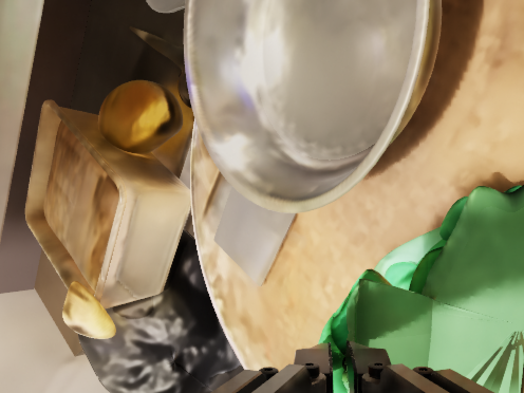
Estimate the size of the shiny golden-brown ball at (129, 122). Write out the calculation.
Physical size ≈ 8.9 cm
Edges: (106, 140), (170, 92)
Size in the image = sqrt((170 - 106)^2 + (140 - 92)^2) = 80 px
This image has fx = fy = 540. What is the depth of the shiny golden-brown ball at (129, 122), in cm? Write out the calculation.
Depth = focal length * physical size / size in the image = 540 * 8.9 / 80 = 60.1 cm
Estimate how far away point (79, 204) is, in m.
0.59
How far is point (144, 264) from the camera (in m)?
0.59
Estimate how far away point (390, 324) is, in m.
0.25
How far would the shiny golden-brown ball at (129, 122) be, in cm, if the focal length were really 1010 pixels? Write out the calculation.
Depth = focal length * physical size / size in the image = 1010 * 8.9 / 80 = 112.4 cm
